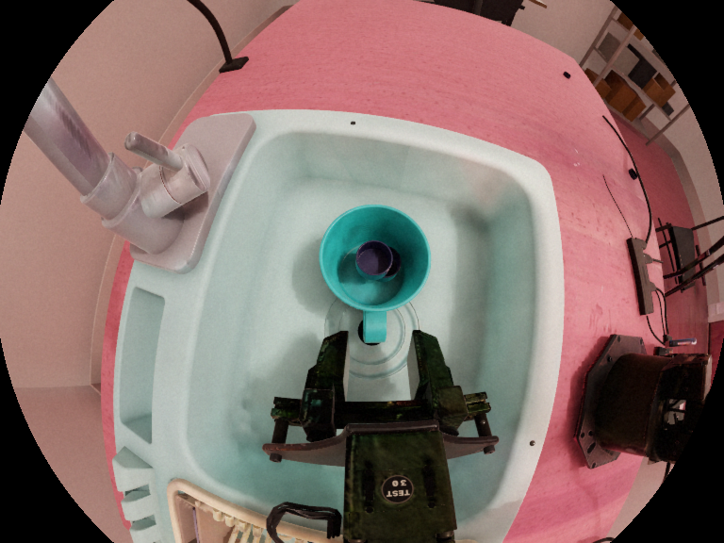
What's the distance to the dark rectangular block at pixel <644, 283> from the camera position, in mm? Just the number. 184
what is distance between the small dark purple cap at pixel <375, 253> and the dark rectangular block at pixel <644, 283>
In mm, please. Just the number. 368
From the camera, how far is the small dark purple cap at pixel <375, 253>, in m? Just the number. 0.163
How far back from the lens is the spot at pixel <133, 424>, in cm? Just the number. 10.0
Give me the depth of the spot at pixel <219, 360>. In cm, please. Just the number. 13.5
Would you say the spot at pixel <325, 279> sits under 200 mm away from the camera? yes
